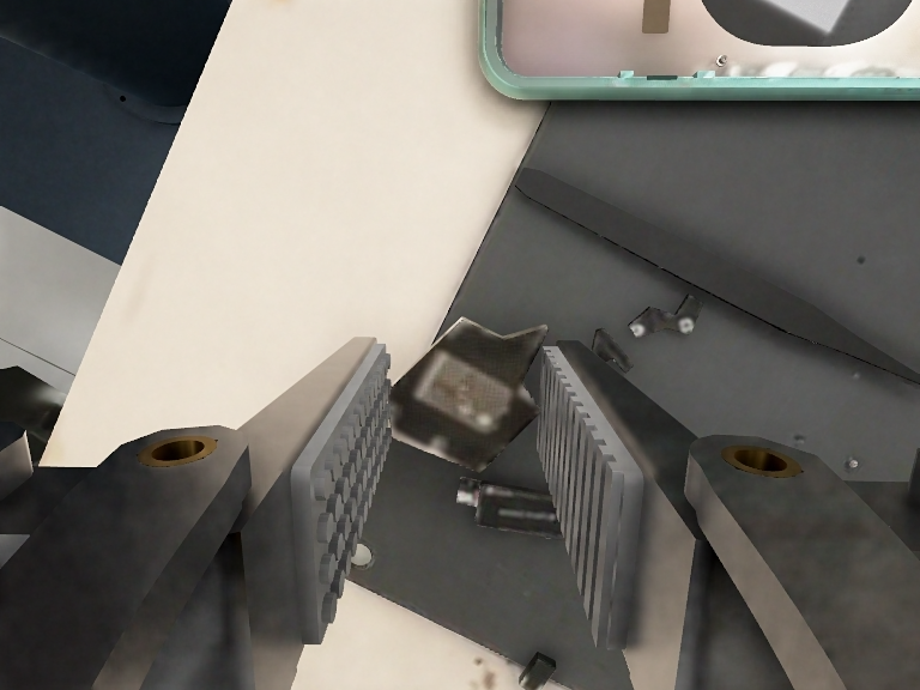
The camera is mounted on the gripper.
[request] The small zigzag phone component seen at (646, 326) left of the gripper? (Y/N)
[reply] N
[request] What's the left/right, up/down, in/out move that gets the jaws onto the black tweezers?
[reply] 72 mm right / 14 mm up / 34 mm forward
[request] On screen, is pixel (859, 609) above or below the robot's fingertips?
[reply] below
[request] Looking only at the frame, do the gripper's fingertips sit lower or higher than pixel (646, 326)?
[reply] lower
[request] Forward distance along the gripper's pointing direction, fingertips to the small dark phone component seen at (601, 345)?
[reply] approximately 38 mm
